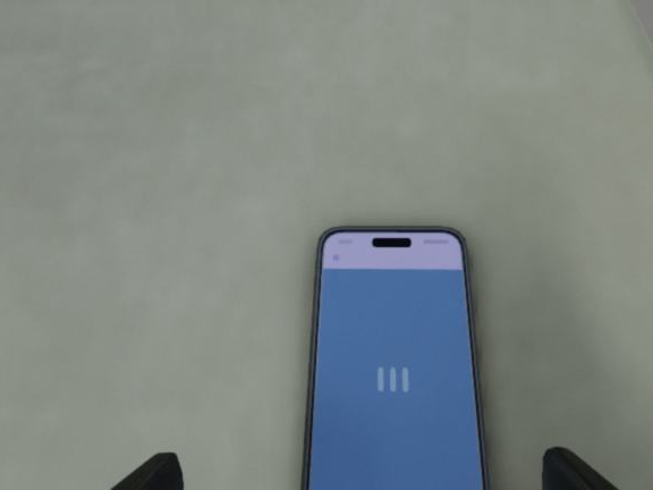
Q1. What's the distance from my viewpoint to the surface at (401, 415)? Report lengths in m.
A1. About 0.149 metres.

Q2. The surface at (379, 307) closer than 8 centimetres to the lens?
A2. No

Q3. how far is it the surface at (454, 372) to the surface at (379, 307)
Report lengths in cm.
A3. Around 4.3 centimetres.

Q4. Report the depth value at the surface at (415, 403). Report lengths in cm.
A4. That's 15.0 centimetres.

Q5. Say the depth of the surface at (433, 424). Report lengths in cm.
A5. Maybe 14.6 centimetres.

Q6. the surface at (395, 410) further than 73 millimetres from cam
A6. Yes

